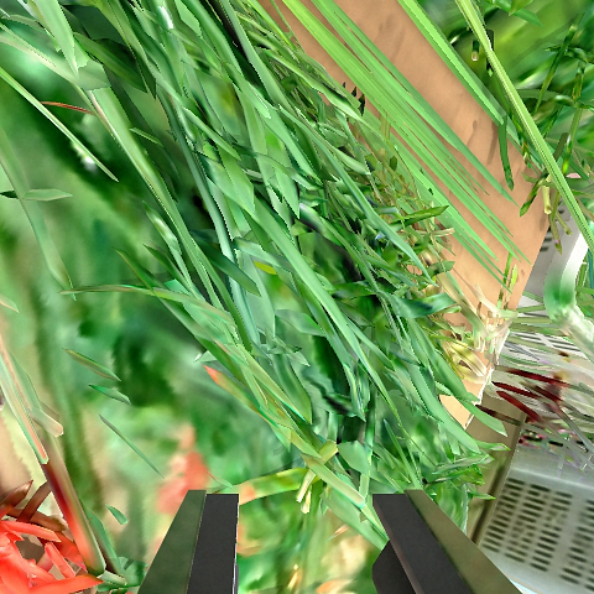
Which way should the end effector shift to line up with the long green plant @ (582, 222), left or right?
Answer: right
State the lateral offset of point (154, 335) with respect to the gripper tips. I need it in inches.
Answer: 2.0 inches to the left
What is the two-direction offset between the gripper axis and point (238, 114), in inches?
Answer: 0.7 inches to the left and 4.9 inches up
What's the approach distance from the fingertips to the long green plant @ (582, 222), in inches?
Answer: 5.0 inches
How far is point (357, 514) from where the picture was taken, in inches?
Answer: 14.0 inches
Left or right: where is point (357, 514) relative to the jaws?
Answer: right
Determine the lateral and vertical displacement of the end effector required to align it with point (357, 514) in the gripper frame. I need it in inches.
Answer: 1.6 inches to the right and 2.4 inches down
